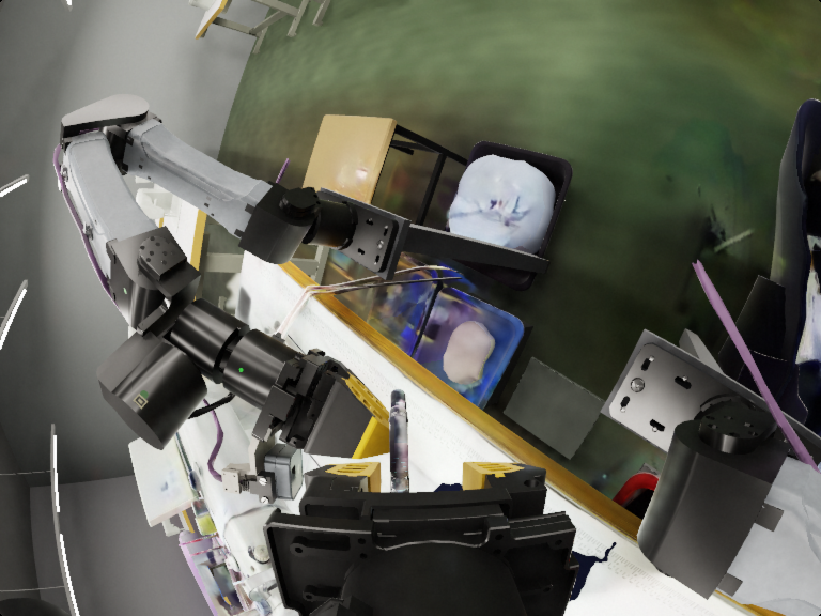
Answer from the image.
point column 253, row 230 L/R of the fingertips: left
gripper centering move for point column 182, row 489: left 345 mm, down 177 mm
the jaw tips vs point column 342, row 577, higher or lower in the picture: higher
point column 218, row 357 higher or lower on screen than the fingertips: higher
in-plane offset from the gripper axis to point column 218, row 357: left 153 mm, up 56 mm
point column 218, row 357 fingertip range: 172 mm
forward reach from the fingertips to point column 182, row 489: 210 mm
